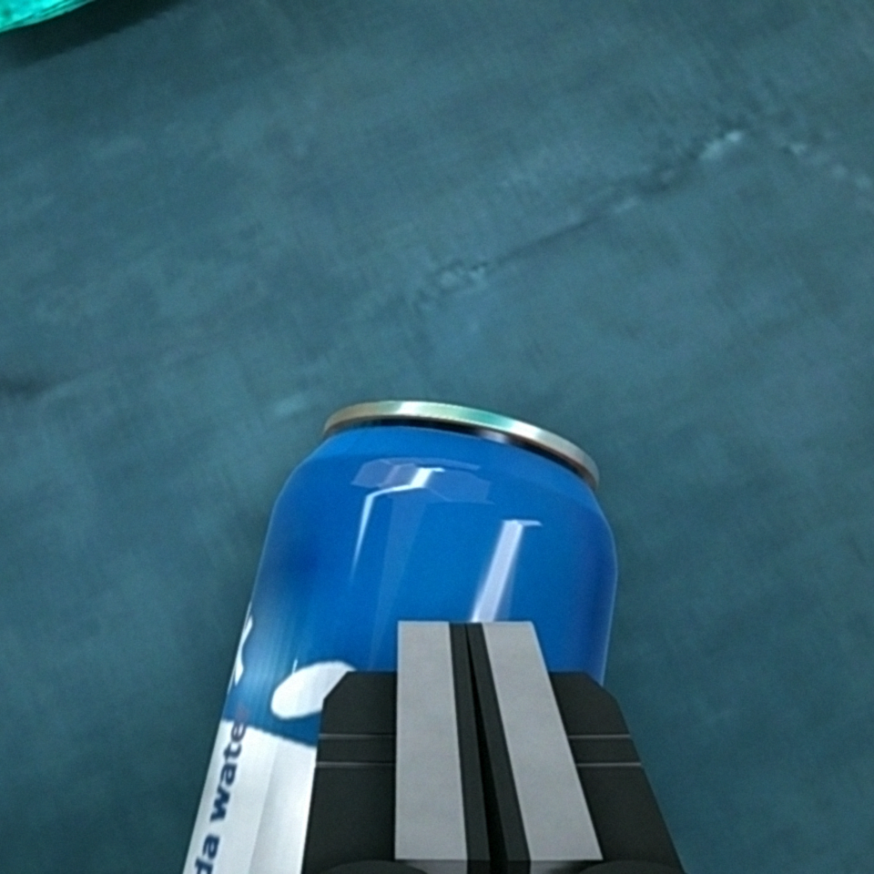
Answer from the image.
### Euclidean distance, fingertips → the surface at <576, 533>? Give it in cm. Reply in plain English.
approx 7.4 cm

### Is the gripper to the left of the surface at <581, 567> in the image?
yep

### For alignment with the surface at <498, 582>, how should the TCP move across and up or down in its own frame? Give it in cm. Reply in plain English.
To line the gripper up with the surface at <498, 582> in its own frame, it should move 1.0 cm to the right and 1.2 cm down.

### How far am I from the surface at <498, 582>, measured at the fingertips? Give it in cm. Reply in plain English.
The surface at <498, 582> is 6.0 cm away.

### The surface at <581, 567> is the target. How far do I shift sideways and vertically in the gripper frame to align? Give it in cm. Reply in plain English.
It's 2.4 cm to the right and 1.4 cm down in the gripper's frame.

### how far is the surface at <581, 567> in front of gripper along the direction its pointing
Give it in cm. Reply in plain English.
The surface at <581, 567>: 6.7 cm.

